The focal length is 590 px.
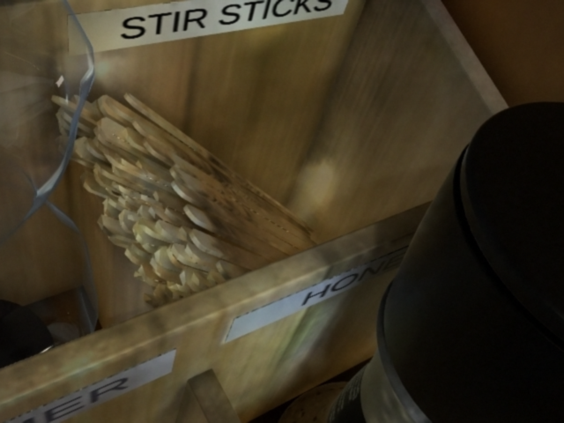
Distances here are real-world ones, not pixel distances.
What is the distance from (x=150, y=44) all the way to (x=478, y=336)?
11.0cm

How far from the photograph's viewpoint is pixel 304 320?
151 millimetres

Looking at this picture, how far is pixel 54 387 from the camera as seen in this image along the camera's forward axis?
10.3 centimetres

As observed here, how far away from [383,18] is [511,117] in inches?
3.48

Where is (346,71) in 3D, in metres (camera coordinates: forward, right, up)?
(0.206, 0.023, 0.049)

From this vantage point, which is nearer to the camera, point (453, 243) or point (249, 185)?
point (453, 243)

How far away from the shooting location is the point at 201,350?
5.03 inches

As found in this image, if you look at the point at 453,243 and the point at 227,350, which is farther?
the point at 227,350

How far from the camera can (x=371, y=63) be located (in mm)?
194

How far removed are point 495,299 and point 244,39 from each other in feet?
0.371

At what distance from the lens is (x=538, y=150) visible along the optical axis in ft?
0.336

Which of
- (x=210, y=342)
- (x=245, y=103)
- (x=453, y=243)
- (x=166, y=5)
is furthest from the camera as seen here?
(x=245, y=103)

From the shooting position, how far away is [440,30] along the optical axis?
167 millimetres

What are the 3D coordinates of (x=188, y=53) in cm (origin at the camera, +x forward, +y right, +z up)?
(16.4, -2.6, 4.4)

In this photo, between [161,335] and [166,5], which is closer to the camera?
[161,335]

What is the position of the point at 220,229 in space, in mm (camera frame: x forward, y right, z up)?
(143, -15, -4)

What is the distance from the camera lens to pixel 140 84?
164 mm

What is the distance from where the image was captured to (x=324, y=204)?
242mm

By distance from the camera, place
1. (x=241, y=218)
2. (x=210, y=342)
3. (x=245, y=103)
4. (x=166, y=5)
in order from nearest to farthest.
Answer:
(x=210, y=342) < (x=166, y=5) < (x=241, y=218) < (x=245, y=103)

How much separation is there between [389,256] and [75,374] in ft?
0.257

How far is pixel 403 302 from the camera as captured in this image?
0.379 ft

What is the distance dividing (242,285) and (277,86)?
9.5 cm

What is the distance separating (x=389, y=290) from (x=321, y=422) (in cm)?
7.0
